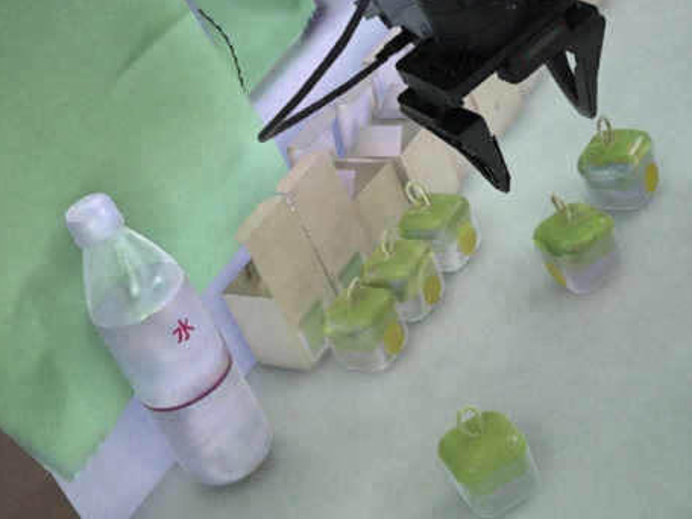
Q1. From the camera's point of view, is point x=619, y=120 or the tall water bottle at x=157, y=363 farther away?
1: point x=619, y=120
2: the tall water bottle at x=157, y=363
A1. 1: point x=619, y=120

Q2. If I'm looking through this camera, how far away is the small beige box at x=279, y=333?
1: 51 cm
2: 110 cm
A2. 2: 110 cm

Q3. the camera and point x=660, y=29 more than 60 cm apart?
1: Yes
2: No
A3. 1: Yes

